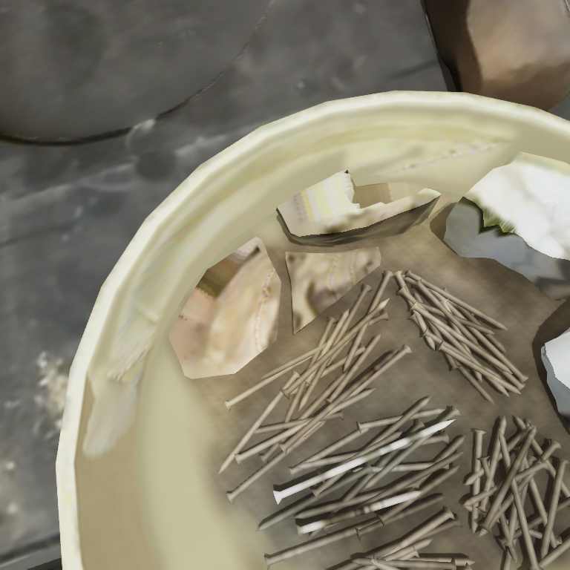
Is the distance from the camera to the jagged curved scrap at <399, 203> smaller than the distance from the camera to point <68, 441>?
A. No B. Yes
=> A
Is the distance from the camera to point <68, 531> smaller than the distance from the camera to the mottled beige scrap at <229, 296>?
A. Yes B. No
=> A
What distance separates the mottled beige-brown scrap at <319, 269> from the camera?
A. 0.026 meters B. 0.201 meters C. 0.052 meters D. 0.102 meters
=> B
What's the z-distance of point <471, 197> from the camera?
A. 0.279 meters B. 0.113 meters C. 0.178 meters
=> C
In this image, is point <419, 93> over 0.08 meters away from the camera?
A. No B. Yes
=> B
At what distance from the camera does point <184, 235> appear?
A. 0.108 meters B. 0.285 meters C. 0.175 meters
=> C
